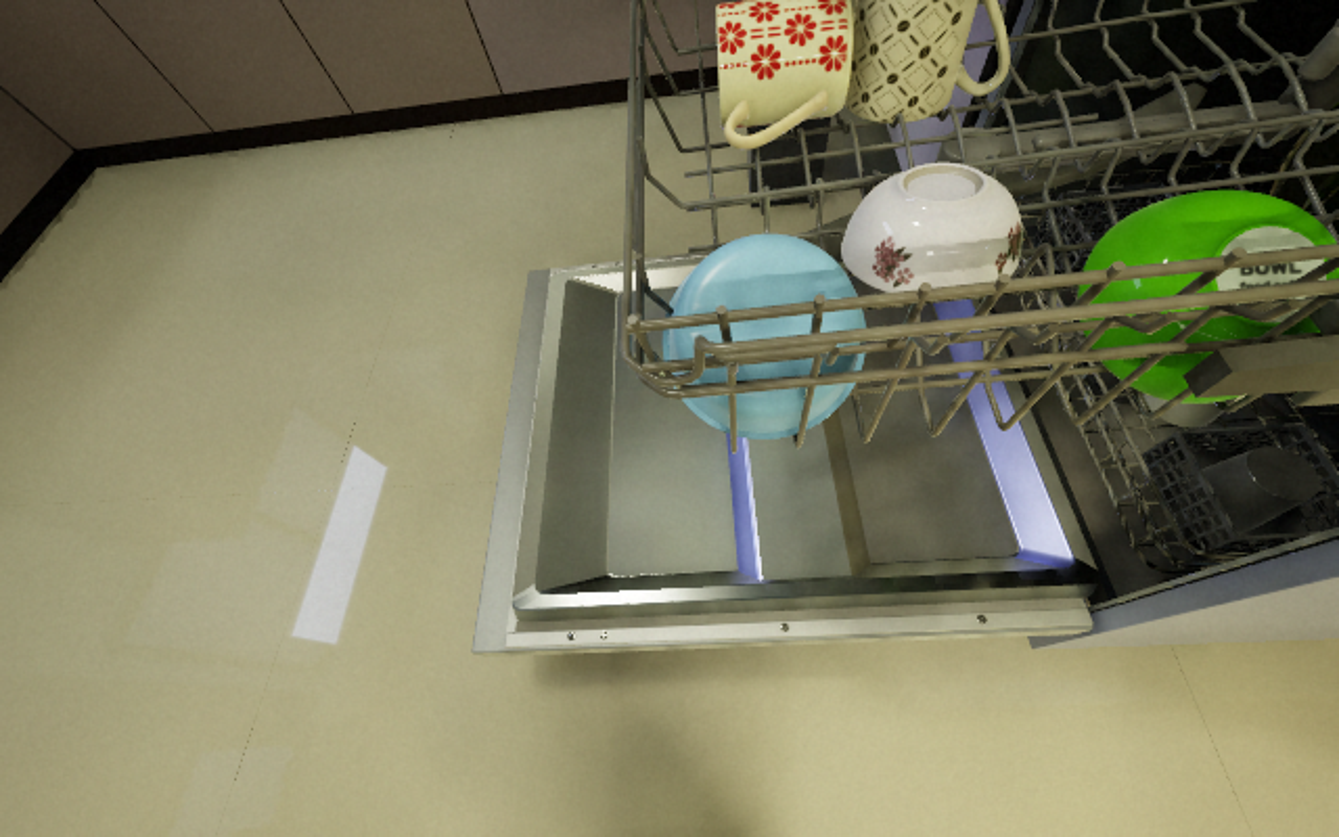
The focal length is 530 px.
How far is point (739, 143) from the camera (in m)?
0.390
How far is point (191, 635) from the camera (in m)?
0.808
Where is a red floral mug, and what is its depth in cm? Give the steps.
Location: (762, 86)
Opposite edges: (718, 75), (848, 75)
Size in pixels = 848 - 718 = 130 px
Actual size ~ 9.3 cm
Depth = focal length * actual size / size in pixels = 530 * 9.3 / 130 = 37.9 cm
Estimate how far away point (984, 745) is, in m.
0.622
